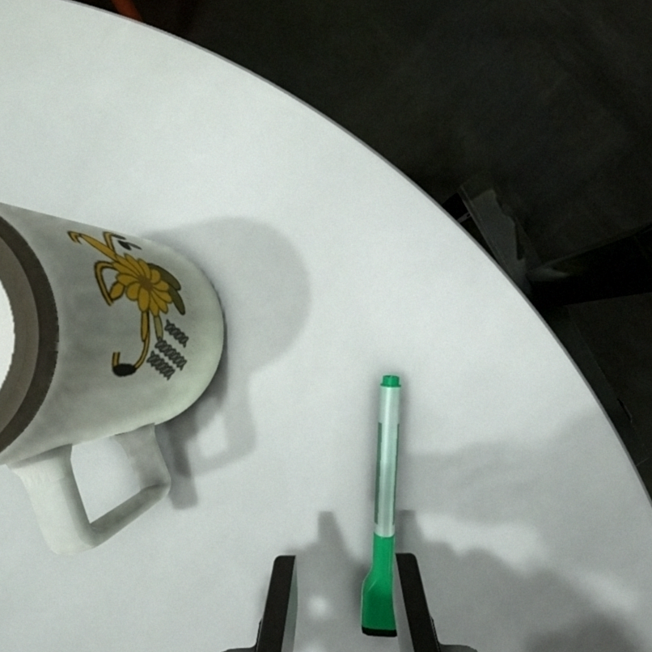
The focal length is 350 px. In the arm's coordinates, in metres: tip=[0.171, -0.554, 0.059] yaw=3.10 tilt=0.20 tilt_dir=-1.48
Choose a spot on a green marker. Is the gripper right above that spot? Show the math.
Green marker: pixel (383, 467)
Spot straight below the gripper: (345, 498)
Error right in the picture ≈ 0.017 m
Error up in the picture ≈ 0.020 m
Picture right, in the arm's axes = (cos(yaw), sin(yaw)) = (cos(3.10), sin(3.10)) = (-0.999, 0.042)
Picture up, in the arm's axes = (-sin(yaw), cos(yaw)) = (-0.042, -0.999)
Move = error right * picture right + error up * picture up = 0.017 * (-0.999, 0.042) + 0.020 * (-0.042, -0.999) = (-0.018, -0.019) m
New position = tip + move = (0.171, -0.554) + (-0.018, -0.019) = (0.153, -0.573) m
Distance to move = sqrt((-0.018)^2 + (-0.019)^2) = 0.026 m
Lined up (within 0.02 m)? 0.026 >= 0.02, so no
